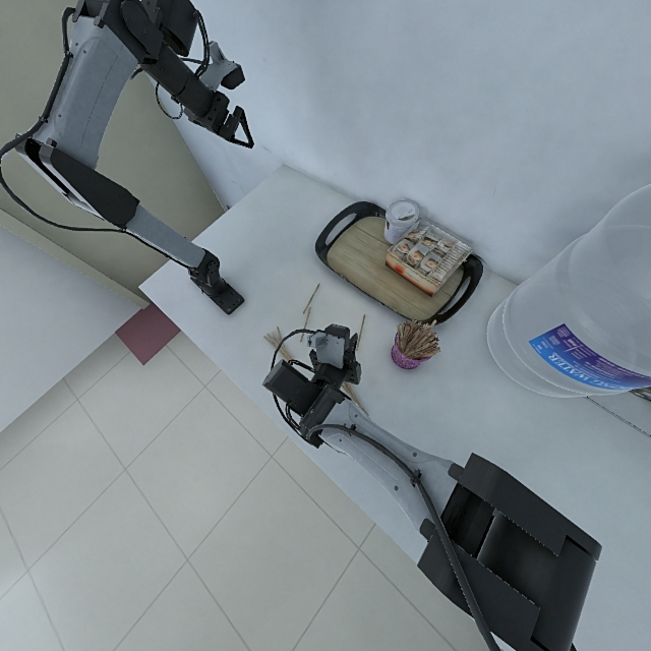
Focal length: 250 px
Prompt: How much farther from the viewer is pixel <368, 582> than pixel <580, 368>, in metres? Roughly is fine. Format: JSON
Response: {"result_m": 0.7}

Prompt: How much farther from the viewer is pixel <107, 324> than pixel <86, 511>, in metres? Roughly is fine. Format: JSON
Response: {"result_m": 0.3}

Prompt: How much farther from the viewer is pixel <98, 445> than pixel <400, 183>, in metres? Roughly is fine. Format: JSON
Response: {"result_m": 0.8}

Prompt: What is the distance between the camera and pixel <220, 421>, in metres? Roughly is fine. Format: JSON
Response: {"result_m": 1.5}

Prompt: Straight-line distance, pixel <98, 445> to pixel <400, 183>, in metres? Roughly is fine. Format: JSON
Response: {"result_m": 2.1}

